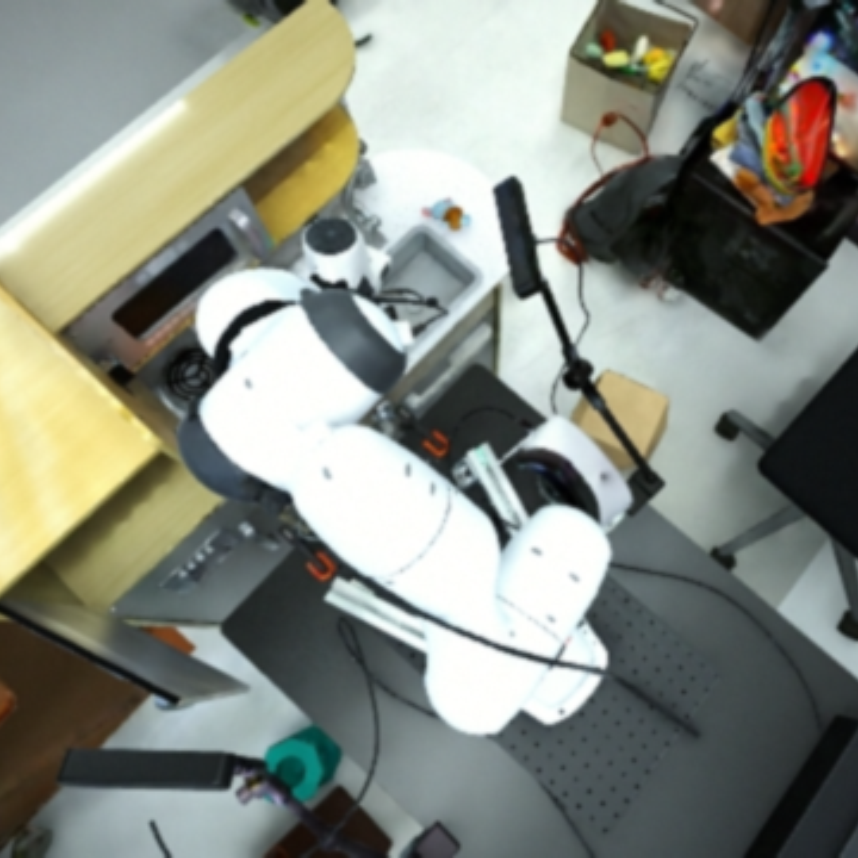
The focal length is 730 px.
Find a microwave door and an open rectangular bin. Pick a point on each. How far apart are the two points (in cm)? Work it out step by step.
Microwave door: pixel (134, 318), depth: about 105.8 cm
Open rectangular bin: pixel (577, 110), depth: about 214.5 cm
Offset in the image plane: about 105.8 cm
Depth offset = 214.5 - 105.8 = 108.7 cm
Straight-line distance = sqrt(offset in the image plane^2 + depth offset^2) = sqrt(105.8^2 + 108.7^2) = 151.7 cm
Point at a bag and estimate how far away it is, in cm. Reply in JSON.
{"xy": [625, 189], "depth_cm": 189.4}
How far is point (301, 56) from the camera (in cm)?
107.9
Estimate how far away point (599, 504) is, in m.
1.052
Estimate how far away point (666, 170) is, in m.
1.860
